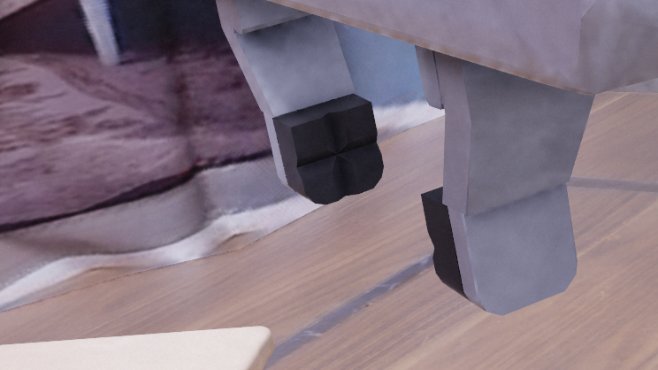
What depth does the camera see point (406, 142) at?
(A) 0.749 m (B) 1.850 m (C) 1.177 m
C

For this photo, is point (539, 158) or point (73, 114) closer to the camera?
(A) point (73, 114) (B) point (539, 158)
B

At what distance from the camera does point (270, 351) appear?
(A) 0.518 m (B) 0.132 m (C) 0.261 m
A

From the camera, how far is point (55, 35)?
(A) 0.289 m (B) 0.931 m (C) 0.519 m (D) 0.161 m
B

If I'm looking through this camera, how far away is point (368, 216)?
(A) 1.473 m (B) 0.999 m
B

